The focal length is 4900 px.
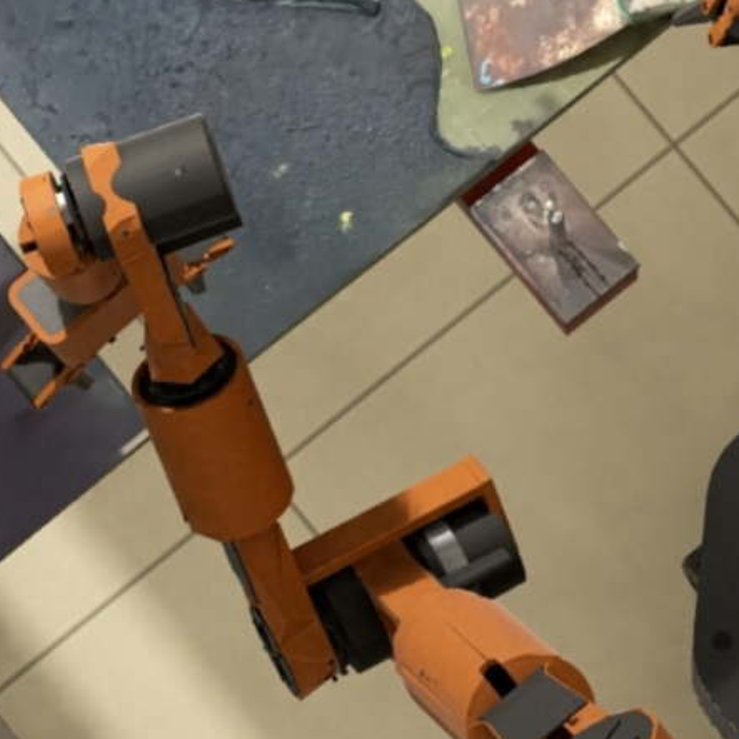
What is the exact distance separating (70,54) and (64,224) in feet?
1.61

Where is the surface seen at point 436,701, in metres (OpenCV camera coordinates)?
(0.033, 0.163, 2.410)

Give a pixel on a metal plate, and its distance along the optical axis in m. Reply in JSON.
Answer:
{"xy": [561, 267], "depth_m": 2.842}

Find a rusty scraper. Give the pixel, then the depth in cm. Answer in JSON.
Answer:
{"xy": [521, 32], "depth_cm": 284.3}

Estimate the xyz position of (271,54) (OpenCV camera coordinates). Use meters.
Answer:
(-0.057, -0.184, 2.857)

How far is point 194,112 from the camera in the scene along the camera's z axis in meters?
2.85

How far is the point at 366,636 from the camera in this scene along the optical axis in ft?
8.44

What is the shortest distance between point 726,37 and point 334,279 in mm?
272

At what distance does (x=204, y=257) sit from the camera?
2.65 m

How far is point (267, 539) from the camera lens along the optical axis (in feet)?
8.31

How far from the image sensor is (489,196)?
2.85 meters

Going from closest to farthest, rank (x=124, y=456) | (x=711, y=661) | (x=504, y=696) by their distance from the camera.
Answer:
1. (x=504, y=696)
2. (x=124, y=456)
3. (x=711, y=661)

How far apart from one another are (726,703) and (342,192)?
0.57 meters

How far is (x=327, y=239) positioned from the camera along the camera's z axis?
2837 mm

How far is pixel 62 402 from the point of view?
2.83 metres

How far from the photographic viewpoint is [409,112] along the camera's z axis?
2.85 m

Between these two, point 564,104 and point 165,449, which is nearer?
point 165,449

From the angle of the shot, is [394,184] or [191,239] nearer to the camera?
[191,239]

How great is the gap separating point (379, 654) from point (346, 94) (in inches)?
16.14
